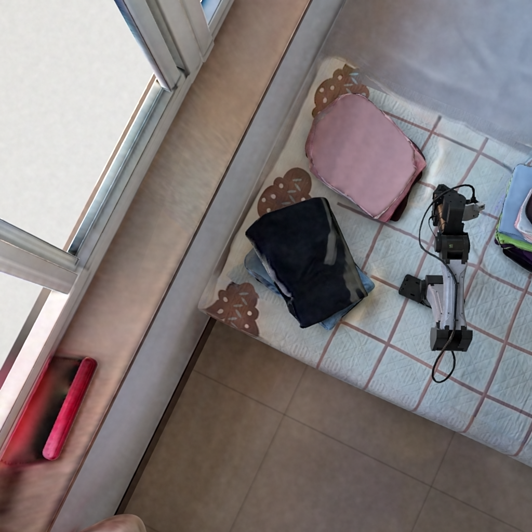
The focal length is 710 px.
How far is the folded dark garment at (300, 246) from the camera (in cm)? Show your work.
Physical size ≈ 35.9 cm
Edge pixels: (281, 207), (334, 313)
Size in pixels = sqrt((334 - 281)^2 + (313 - 207)^2) = 119 px
Depth = focal length * physical size / size in pixels = 710 * 35.9 / 119 = 214.2 cm
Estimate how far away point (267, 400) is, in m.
2.71
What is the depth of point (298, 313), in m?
2.13
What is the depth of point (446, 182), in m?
2.28
